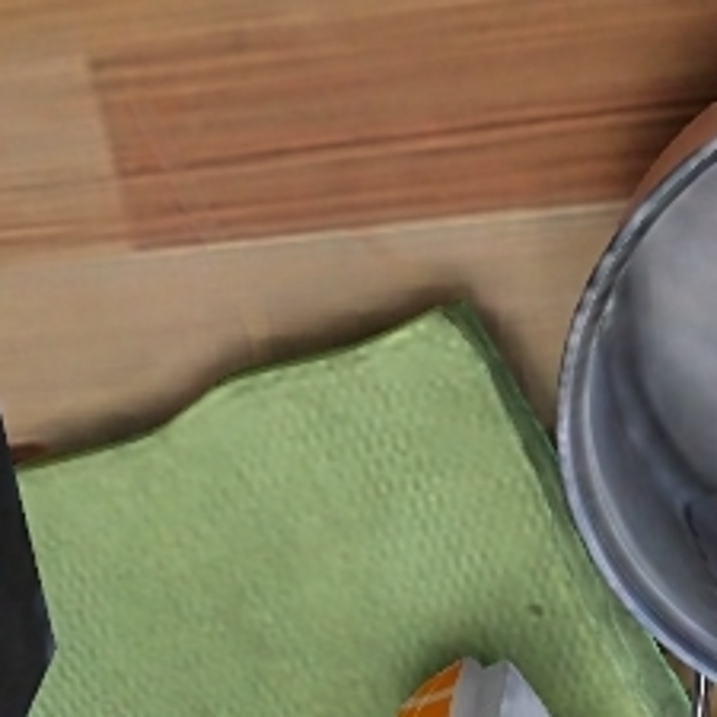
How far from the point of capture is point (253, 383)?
0.701 ft

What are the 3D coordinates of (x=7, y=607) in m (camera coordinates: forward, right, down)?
(0.098, -0.022, 0.016)

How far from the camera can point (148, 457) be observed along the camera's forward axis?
223 millimetres

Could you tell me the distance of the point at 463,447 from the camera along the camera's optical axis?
213mm

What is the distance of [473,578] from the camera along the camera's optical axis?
8.84 inches

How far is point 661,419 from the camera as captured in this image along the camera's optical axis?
0.213 metres

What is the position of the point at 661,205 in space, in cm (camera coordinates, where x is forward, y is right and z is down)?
(16.9, 3.6, -1.8)

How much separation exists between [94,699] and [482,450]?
0.081 metres

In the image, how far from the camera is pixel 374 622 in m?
0.231

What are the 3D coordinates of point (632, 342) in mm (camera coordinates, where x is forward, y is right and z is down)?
(208, 39, -2)

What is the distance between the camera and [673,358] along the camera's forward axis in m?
0.208

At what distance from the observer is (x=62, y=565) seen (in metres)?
0.235

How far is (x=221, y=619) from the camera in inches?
9.28
